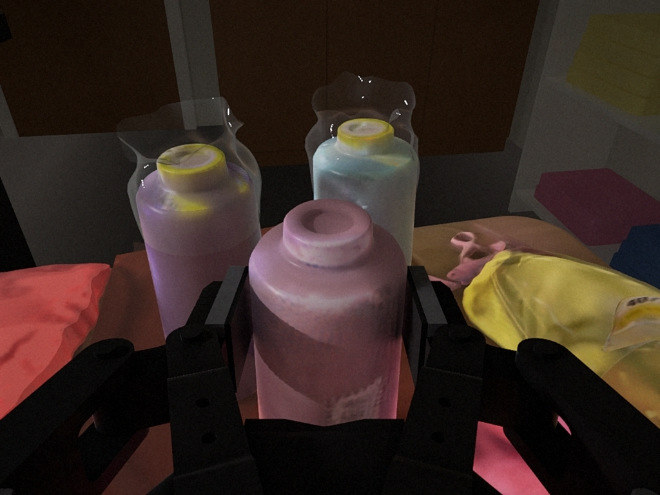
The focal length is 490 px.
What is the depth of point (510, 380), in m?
0.112
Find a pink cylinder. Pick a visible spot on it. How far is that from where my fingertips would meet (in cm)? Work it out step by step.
Where the fingertips would meet: at (326, 297), depth ~ 16.0 cm
Pink cylinder: at (358, 288), depth ~ 13.4 cm
Forward = object depth - fingertip depth = 13.4 - 16.0 = -2.6 cm
Right of the fingertips ~ 0.9 cm
Down from the fingertips ~ -0.5 cm
Distance = sqrt(forward**2 + right**2 + down**2) = sqrt((-2.6)**2 + 0.9**2 + (-0.5)**2) = 2.8 cm
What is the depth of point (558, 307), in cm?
24.3
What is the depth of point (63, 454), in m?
0.094
